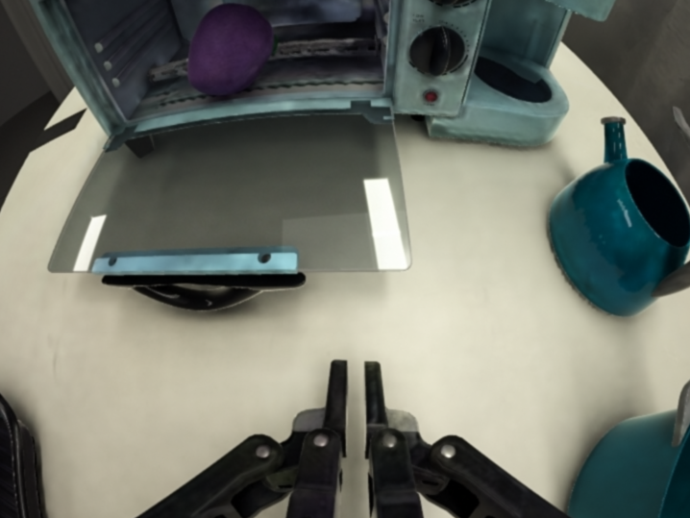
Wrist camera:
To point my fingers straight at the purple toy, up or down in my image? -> Up
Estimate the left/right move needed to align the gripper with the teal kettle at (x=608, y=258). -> Right by 6.5 inches
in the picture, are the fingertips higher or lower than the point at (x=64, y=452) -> Higher
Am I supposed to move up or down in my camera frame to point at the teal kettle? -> Up
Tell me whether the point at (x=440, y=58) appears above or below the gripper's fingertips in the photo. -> Above
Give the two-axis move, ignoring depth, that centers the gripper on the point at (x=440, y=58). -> Right by 2.1 inches / up by 5.9 inches
